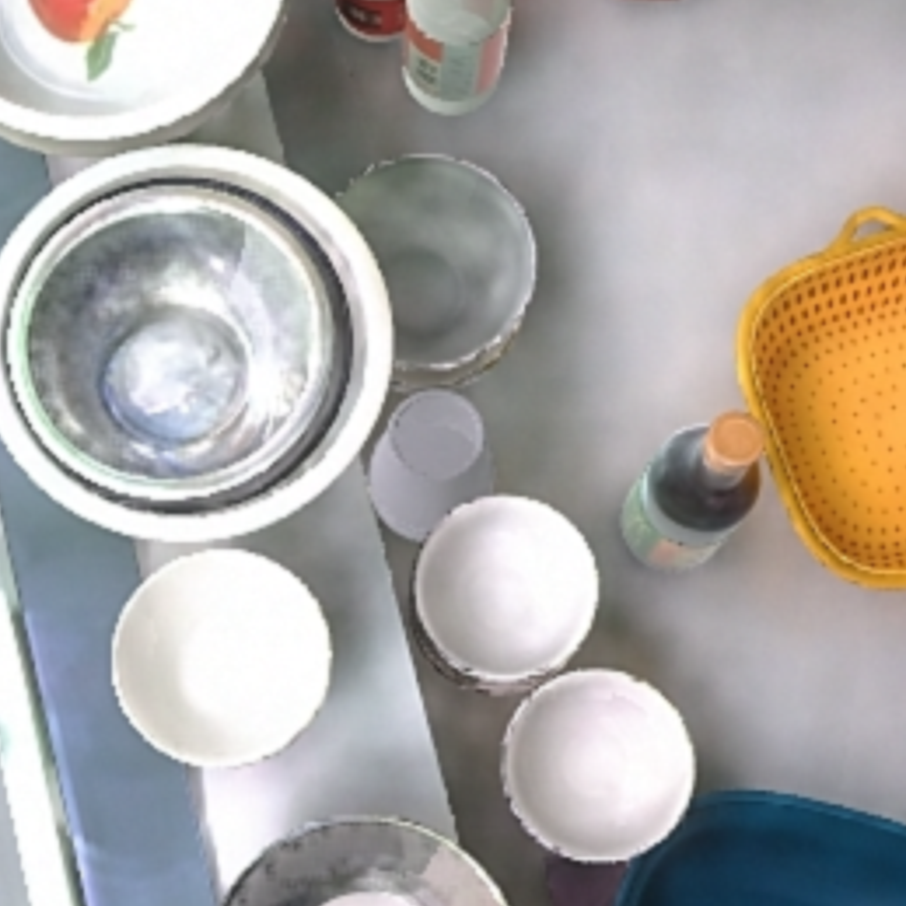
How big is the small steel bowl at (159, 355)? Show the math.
True size ≈ 17.8 cm
Edge pixels: (11, 342), (334, 342)
Apparent size = 334 - 11 = 323 px
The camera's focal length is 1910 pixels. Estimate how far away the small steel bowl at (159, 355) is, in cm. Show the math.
Distance from the camera = focal length × true size / apparent size = 1910 × 17.8 / 323 = 105.3 cm
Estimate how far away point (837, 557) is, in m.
1.192
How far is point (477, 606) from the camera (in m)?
1.205
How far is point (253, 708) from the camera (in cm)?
107.2
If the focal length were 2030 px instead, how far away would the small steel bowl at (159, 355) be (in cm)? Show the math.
Distance from the camera = focal length × true size / apparent size = 2030 × 17.8 / 323 = 111.9 cm
